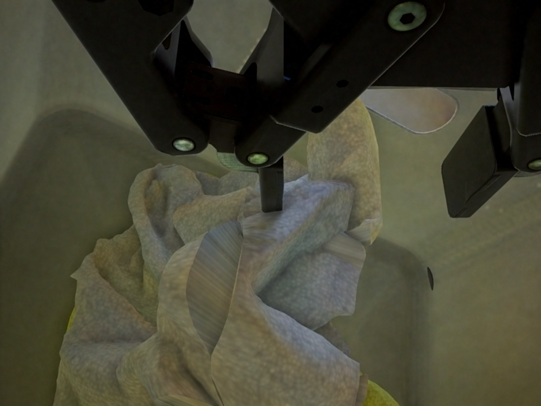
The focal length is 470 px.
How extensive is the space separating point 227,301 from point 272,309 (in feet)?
0.06

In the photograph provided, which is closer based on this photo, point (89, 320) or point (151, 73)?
point (151, 73)

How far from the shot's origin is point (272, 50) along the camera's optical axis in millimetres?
111

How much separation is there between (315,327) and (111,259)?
0.10m

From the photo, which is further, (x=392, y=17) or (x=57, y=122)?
(x=57, y=122)

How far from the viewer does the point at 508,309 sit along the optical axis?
277 mm

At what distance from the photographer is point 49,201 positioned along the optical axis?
0.792 ft

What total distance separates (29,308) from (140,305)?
0.06m

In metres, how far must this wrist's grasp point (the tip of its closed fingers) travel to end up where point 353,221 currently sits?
0.02

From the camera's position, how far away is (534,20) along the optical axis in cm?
7.5

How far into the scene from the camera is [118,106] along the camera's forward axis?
0.27 m

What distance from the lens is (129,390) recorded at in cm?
15.0

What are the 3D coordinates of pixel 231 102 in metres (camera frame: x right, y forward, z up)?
(-0.010, 0.119, 0.025)

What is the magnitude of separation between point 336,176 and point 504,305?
162 millimetres

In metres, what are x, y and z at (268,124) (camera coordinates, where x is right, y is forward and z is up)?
(0.000, 0.108, 0.018)

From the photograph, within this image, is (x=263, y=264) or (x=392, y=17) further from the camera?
(x=263, y=264)

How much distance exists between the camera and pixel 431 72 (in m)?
0.10

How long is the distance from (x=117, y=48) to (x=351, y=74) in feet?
0.14

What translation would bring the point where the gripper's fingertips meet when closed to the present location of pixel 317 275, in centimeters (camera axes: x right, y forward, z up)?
(-1.6, -0.3, -2.8)

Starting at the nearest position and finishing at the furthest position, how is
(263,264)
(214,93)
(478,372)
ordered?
(214,93) < (263,264) < (478,372)

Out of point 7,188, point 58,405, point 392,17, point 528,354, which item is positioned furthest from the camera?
point 528,354

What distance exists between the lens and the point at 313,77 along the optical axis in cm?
8.9

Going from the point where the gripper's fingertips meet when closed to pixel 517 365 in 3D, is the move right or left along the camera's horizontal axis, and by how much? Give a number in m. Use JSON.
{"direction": "right", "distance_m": 0.101}

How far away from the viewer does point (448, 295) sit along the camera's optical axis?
1.049 ft

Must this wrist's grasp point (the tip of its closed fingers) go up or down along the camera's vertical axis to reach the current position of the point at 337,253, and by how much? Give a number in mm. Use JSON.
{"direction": "down", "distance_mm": 21}

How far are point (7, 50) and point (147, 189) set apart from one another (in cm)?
7.8

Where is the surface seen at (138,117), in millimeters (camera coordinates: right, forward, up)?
(-29, 106, 19)
